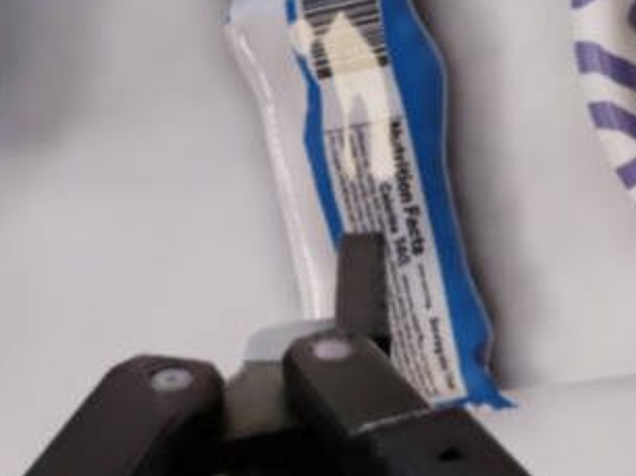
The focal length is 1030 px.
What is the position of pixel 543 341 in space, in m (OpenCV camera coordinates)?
(0.056, 0.026, 0.252)

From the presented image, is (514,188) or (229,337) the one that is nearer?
(514,188)

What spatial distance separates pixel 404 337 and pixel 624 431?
6.2cm

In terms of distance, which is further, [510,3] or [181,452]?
[510,3]

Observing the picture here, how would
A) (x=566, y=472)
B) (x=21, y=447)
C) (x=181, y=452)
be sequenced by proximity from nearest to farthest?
1. (x=181, y=452)
2. (x=566, y=472)
3. (x=21, y=447)

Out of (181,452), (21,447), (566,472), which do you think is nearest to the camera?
(181,452)

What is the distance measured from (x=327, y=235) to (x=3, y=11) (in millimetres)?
105

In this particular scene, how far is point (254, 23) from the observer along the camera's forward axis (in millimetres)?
239

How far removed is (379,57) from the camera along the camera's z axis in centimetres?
23.3

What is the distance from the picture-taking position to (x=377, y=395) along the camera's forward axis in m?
0.11

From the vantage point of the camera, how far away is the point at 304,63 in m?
0.24

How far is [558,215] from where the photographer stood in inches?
9.64

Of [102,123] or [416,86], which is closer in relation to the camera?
[416,86]

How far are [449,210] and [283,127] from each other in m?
0.04

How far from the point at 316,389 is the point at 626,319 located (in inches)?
6.07

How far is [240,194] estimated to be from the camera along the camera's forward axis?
0.27 metres

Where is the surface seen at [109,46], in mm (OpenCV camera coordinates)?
(-53, -49, 266)

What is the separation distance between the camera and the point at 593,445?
25.8 cm

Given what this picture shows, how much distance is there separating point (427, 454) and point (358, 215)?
0.15 metres

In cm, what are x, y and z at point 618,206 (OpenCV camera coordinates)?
(7.1, -0.7, 24.1)

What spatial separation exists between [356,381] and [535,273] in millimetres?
145

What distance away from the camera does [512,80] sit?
24.0 centimetres

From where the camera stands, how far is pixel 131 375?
0.12 metres
